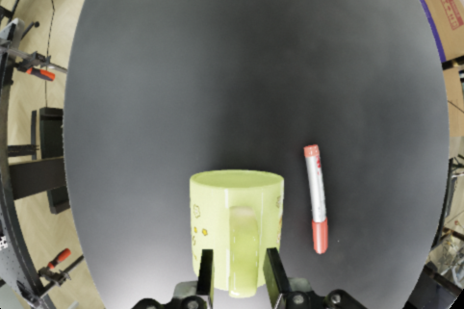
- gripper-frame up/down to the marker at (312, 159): up by 3.8 cm
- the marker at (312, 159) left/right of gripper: right
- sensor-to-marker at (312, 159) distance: 19.6 cm
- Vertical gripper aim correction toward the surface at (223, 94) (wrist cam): up
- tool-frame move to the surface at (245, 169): right by 1.4 cm / up by 2.2 cm / forward by 11.0 cm
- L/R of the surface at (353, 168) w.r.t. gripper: right
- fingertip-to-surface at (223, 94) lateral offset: left by 1.1 cm
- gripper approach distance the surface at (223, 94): 12.6 cm
